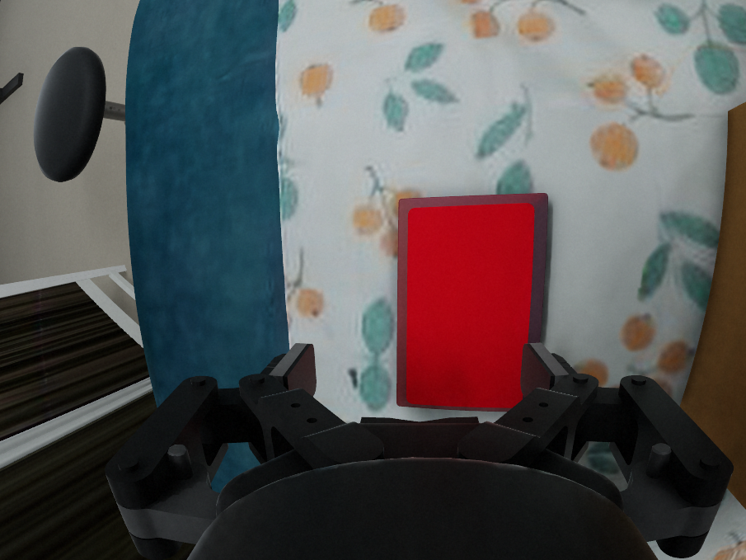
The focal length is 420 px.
How far should the hand move laterally to line up with the red rectangular box at x=455, y=362 (metres)?
For the red rectangular box at x=455, y=362: 0.022 meters right.
How far should the hand move laterally to line up with the surface at x=665, y=86 (metres)?
For the surface at x=665, y=86: 0.146 meters right.
How far should the hand move laterally to line up with the surface at x=458, y=204 (metres)?
For the surface at x=458, y=204: 0.022 meters right.
How far should the hand move laterally to line up with the surface at x=734, y=276 (metres)?
For the surface at x=734, y=276: 0.171 meters right.
What's the along-axis gap between the gripper tips and the red rectangular box at x=455, y=362 (metres)?
Estimated 0.060 meters.
Approach-axis distance from fingertips to the surface at x=665, y=86, please. Report lengths in metres.
Approximately 0.045 meters.
Looking through the wrist camera, do I go up or down to face the red rectangular box at x=455, y=362 head-on?
Move down in the image.
